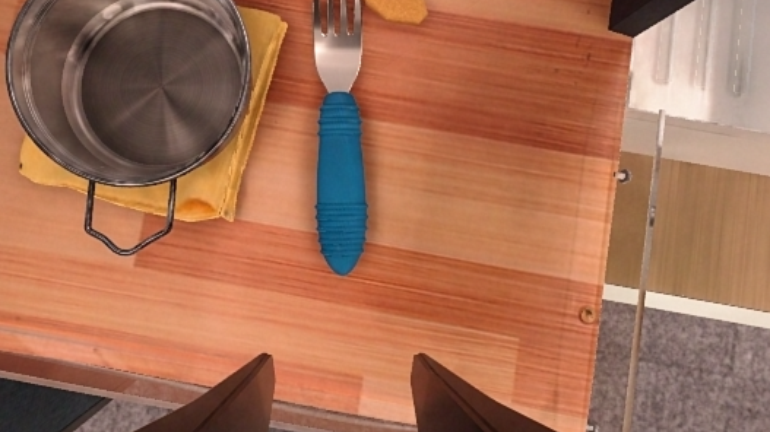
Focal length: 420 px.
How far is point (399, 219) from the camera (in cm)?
20.1
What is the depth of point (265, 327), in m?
0.197
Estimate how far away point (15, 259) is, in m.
0.200
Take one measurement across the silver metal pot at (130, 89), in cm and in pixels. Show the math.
Actual size ≈ 9.7 cm
Opposite edges: (30, 139), (241, 13)
Size in pixels = √((241 - 30)² + (139 - 13)²) = 246 px
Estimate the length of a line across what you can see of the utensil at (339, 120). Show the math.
Actual size ≈ 12.8 cm
Opposite edges: (339, 13), (341, 275)
Size in pixels = √((341 - 339)² + (275 - 13)²) = 262 px
